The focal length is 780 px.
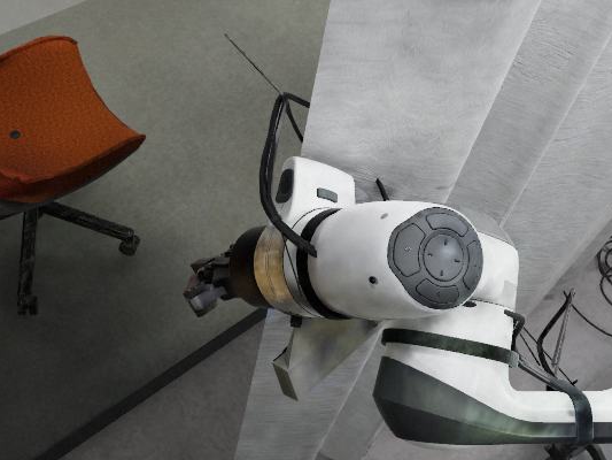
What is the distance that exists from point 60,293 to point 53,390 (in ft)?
1.008

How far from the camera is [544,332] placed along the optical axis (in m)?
0.886

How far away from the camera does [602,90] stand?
3.873 feet

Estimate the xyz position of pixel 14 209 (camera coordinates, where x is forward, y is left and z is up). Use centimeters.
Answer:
(198.5, 74.6, 5.1)

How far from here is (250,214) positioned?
2597mm

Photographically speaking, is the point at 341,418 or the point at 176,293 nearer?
the point at 341,418

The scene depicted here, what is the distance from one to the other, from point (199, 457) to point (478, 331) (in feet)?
5.562

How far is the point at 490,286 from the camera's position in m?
0.569

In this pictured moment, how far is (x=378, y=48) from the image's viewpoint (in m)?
0.583

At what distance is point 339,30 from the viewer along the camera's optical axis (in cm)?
56.5

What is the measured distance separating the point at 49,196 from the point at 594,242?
1.510 metres

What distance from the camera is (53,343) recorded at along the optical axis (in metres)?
2.246

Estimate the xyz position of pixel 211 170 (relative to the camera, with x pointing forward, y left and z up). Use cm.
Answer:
(267.5, 32.3, 20.3)

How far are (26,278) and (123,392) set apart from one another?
429 mm

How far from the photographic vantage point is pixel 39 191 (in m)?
1.982

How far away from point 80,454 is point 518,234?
1.308 meters

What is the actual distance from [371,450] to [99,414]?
0.767 m

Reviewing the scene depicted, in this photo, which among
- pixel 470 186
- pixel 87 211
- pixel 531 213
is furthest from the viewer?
pixel 87 211

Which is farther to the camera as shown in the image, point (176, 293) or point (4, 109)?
point (176, 293)

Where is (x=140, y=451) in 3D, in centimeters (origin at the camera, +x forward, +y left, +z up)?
(211.1, 44.9, -60.0)

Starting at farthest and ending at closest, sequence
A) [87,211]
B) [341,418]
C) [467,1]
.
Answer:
[87,211], [341,418], [467,1]

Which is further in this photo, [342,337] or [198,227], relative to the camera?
[198,227]

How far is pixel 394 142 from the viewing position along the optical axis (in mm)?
672
